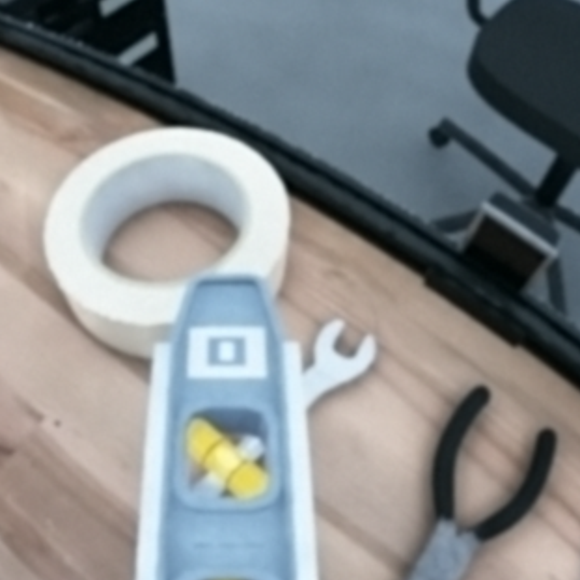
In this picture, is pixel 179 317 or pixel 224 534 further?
pixel 179 317

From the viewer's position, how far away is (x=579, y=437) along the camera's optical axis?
0.27m

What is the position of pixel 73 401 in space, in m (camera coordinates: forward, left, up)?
(0.258, 0.103, -0.052)

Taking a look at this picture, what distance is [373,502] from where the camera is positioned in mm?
244

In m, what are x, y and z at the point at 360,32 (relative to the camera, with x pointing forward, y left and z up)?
(1.638, -0.224, 0.779)

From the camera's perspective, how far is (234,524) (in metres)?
0.13

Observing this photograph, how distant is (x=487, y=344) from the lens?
11.34 inches

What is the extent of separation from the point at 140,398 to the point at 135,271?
0.07 m

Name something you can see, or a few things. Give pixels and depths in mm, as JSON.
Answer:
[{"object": "silver wrench", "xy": [314, 381], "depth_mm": 265}, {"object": "blue spirit level", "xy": [224, 375], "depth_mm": 161}]

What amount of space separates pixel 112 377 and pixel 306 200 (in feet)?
0.46

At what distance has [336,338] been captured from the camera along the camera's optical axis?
284mm

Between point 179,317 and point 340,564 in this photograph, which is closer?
point 179,317

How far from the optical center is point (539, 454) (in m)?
0.25

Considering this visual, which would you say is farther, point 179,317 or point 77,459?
point 77,459

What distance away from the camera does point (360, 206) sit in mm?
301

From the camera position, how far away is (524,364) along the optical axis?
11.17 inches

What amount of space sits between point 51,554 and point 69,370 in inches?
3.54

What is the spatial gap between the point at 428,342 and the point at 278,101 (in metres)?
1.27
